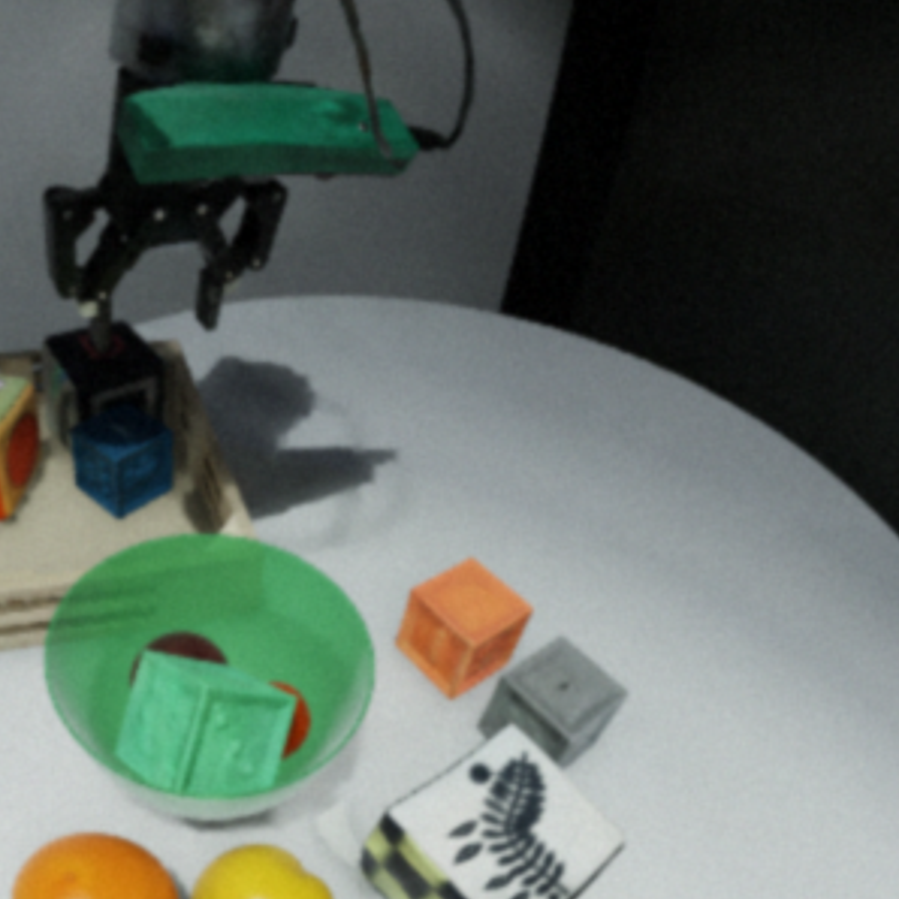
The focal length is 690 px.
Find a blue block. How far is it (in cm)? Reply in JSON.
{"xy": [140, 457], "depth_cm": 46.2}
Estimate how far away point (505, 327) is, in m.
0.893
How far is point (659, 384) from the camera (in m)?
0.838
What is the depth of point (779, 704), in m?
0.419
